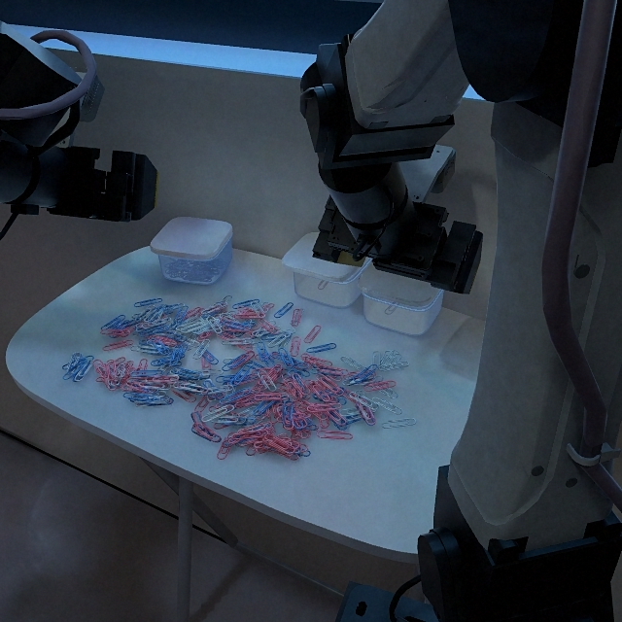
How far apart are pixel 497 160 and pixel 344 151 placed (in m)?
0.20

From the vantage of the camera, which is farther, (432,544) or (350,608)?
(350,608)

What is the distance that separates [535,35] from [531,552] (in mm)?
222

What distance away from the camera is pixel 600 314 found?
23.6 centimetres

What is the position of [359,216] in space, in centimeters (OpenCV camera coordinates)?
(3.7, -7.2, 51.7)

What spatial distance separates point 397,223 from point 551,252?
0.36 m

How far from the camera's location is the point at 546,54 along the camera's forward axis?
180 millimetres

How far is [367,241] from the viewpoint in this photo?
0.54 meters

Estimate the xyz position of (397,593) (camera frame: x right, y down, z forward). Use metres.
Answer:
(0.051, 0.169, 0.405)

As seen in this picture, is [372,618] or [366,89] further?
[372,618]

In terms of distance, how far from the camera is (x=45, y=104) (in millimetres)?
460

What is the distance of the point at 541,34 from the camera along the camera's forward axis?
17.7 centimetres

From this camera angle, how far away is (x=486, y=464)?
0.30m

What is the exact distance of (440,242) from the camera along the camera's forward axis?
1.858 feet

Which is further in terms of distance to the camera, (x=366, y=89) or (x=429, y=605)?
(x=429, y=605)

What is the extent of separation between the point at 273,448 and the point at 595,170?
0.41 m

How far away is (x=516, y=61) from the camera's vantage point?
0.19 m
